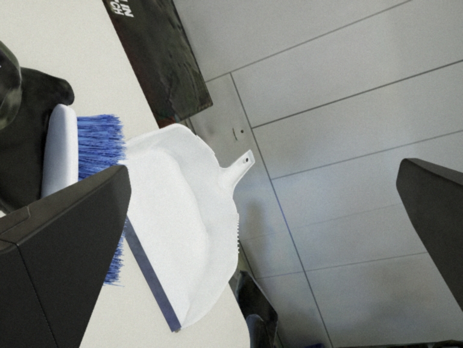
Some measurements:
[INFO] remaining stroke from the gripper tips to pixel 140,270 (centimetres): 21.4
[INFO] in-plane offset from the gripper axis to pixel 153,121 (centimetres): left 12.5, down 12.3
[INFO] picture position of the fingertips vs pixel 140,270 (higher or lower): higher
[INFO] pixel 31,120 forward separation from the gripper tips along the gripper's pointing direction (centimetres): 19.9
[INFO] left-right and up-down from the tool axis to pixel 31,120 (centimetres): left 18.7, down 5.0
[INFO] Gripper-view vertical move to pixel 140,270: down
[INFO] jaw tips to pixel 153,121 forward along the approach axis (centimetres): 39.9
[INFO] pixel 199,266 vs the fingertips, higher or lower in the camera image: lower
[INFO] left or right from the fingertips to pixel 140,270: left
